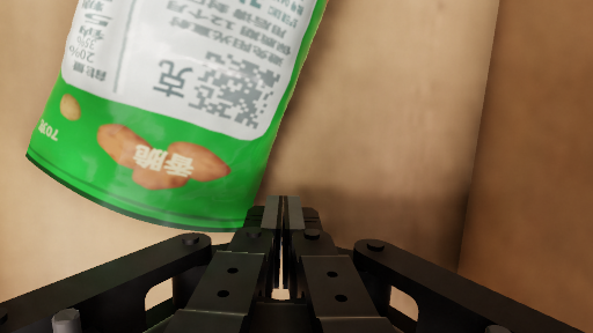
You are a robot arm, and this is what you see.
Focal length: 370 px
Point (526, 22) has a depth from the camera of 147 mm.
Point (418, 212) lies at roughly 184 mm from the camera.
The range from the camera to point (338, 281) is 81 mm.
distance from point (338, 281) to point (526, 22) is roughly 129 mm
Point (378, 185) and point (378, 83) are 48 mm apart.
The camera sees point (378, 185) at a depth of 181 mm.
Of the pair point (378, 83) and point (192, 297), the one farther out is point (378, 83).
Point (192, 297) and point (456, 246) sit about 154 mm from each other.
